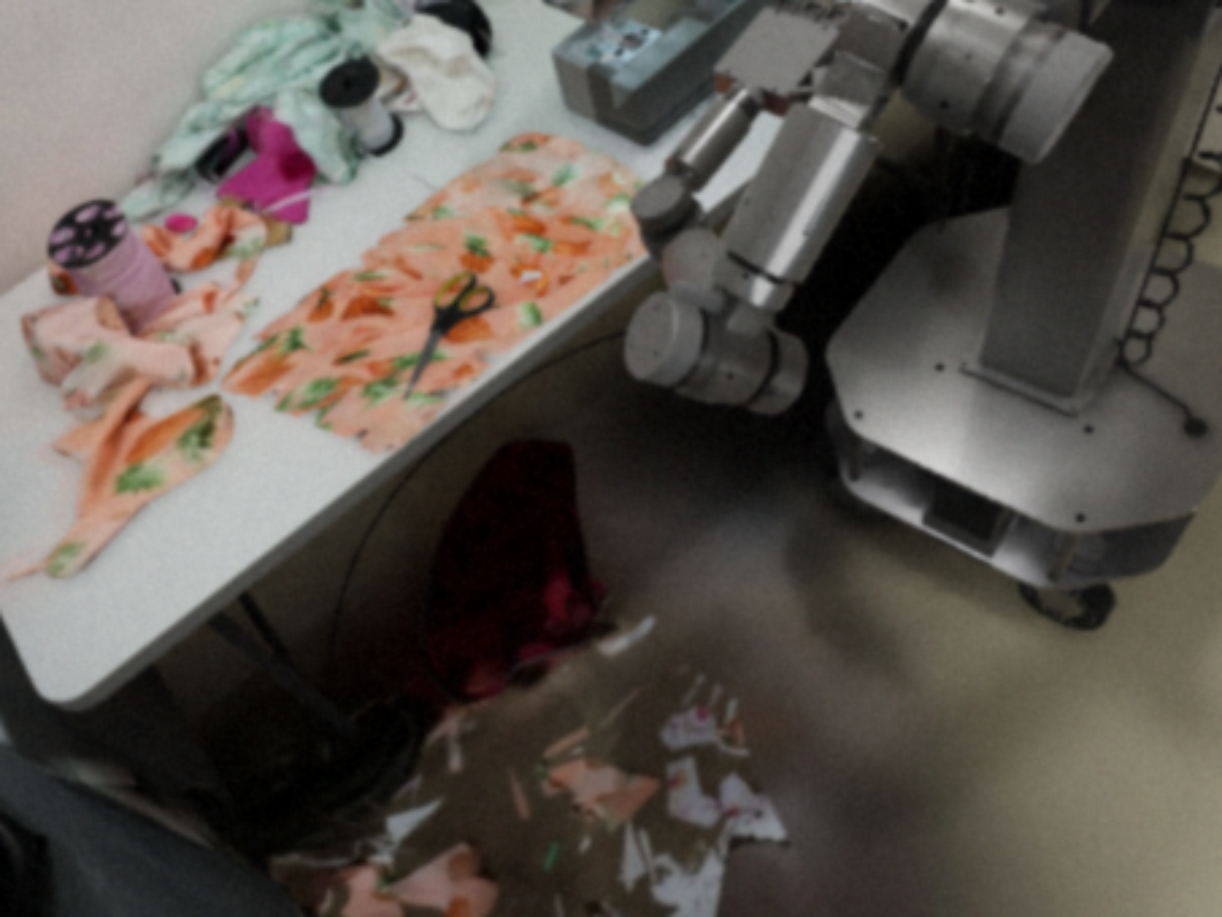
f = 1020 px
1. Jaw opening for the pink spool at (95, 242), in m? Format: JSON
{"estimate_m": 0.11}
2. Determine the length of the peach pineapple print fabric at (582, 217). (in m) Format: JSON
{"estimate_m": 0.55}
